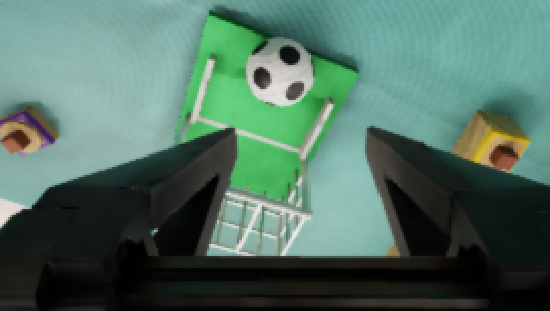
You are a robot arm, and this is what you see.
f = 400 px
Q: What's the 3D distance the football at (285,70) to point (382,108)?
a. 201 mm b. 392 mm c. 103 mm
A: c.
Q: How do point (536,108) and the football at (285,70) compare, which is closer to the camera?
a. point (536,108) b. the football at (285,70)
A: b.
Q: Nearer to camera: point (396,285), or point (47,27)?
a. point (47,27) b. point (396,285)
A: b.
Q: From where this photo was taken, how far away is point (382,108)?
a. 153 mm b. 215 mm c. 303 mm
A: c.
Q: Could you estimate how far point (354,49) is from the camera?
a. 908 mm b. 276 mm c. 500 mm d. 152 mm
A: b.
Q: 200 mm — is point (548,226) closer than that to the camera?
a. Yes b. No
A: a.
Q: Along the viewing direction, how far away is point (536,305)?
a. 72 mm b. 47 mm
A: a.
